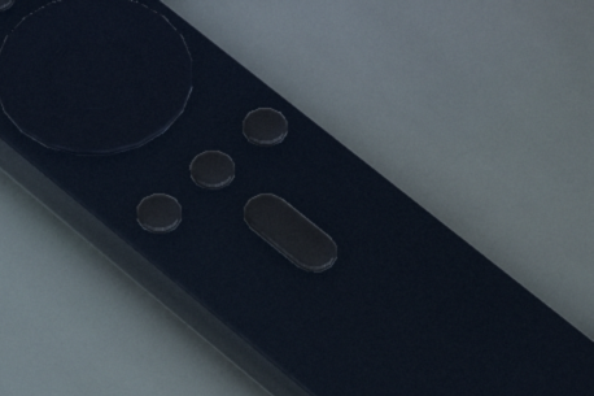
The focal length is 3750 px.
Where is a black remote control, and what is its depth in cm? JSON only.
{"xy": [278, 233], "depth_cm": 56.6}
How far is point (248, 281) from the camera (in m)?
0.563
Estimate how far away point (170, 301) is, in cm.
57.0
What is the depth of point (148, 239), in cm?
56.8
